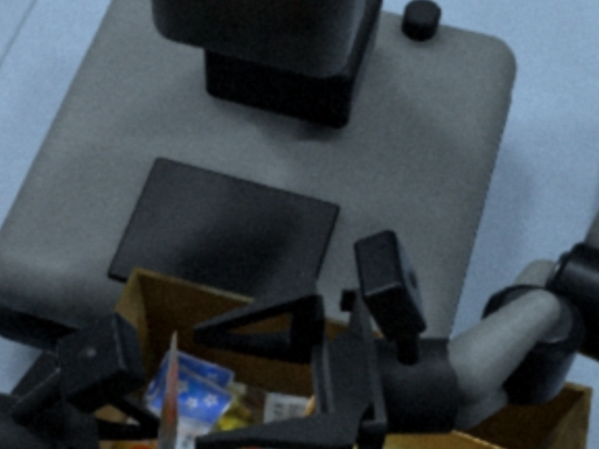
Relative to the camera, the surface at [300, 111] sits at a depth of 109.9 centimetres.
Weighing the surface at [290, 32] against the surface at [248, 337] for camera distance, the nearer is the surface at [248, 337].
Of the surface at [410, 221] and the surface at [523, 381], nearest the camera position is the surface at [523, 381].
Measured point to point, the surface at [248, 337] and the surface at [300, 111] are 50.8 centimetres apart.
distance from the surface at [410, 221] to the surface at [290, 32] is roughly 30.0 centimetres
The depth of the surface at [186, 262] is 101.1 centimetres.
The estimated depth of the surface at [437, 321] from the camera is 101.2 centimetres.
